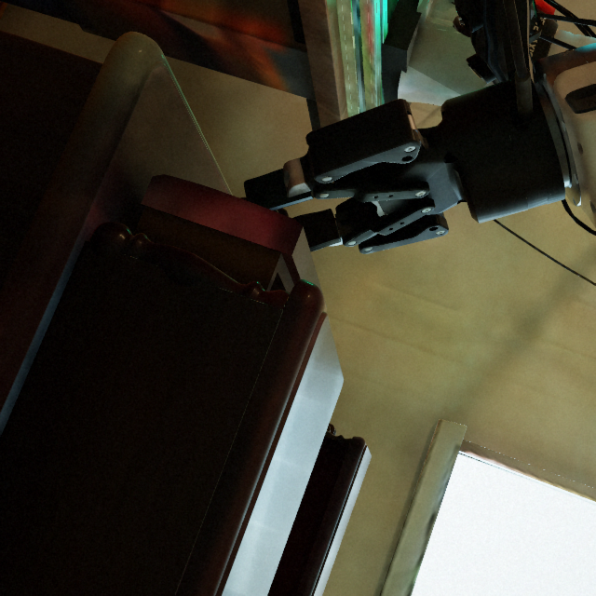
What is the depth value of the point at x=131, y=137?
1. 47.3 cm
2. 10.4 cm
3. 22.1 cm
1. 47.3 cm
Is the point at x=161, y=184 or is the point at x=162, y=548 the farther one from the camera?
1. the point at x=161, y=184
2. the point at x=162, y=548
1. the point at x=161, y=184
The point at x=262, y=346 is less than 60 cm from camera, true?
1. No
2. Yes
2. Yes
